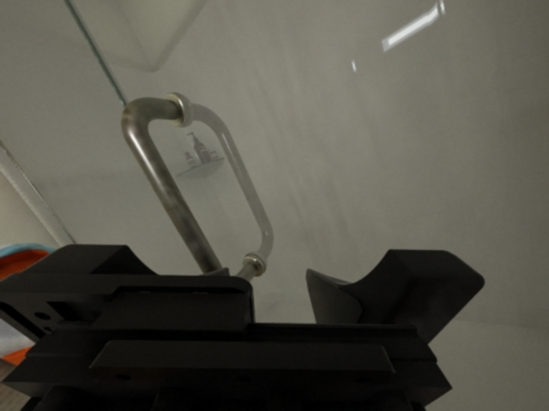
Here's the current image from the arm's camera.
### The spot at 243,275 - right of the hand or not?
nope

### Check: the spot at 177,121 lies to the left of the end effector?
yep

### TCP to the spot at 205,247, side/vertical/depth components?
Estimate: 0.061 m left, 0.016 m up and 0.016 m forward.

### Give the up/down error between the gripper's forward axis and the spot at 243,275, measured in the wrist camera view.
Nudge it 0.037 m down.

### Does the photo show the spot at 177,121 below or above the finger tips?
In the photo, the spot at 177,121 is above the finger tips.

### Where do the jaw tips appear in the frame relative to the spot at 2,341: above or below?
In the frame, the jaw tips are above the spot at 2,341.

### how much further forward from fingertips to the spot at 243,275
0.026 m or so.

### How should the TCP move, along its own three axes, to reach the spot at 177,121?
In the tool frame, the offset from the fingertips to the spot at 177,121 is 0.099 m left, 0.122 m up and 0.095 m forward.

